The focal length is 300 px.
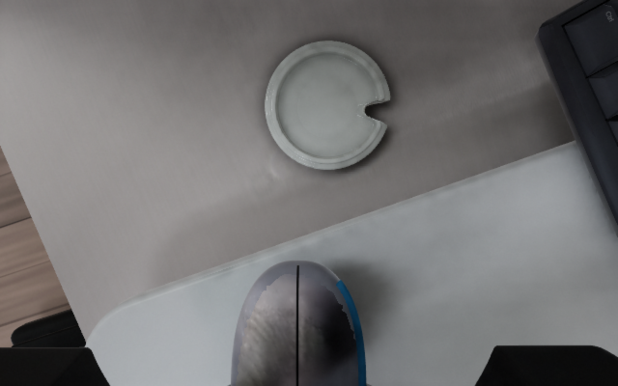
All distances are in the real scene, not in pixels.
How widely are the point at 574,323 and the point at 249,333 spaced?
19.2 centimetres

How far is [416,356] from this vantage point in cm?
18.0

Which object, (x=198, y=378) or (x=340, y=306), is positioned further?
(x=198, y=378)

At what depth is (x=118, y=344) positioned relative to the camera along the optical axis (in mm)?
180

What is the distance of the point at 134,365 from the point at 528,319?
240 millimetres

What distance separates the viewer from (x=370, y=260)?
6.85 inches

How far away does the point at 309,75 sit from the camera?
21.3 cm

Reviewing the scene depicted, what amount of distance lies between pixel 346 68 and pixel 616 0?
13.9cm

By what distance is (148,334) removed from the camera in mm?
179

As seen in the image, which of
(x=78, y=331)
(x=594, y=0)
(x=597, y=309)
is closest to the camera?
(x=594, y=0)

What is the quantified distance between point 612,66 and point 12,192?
1420mm

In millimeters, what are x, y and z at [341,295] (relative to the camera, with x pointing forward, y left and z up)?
(124, -14, -43)

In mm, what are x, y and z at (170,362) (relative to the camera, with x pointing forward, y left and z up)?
(181, 85, -103)

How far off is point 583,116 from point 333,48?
0.482ft

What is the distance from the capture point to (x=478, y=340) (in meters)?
0.178

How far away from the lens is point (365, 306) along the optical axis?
177 millimetres

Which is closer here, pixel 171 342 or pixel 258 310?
pixel 258 310

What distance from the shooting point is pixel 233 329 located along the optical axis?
0.179 metres

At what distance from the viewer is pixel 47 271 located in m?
1.016

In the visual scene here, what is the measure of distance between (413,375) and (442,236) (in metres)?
0.088

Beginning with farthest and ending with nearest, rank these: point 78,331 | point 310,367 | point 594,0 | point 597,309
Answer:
1. point 78,331
2. point 597,309
3. point 594,0
4. point 310,367

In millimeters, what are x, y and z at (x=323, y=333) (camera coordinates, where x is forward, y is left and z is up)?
(116, -6, -55)
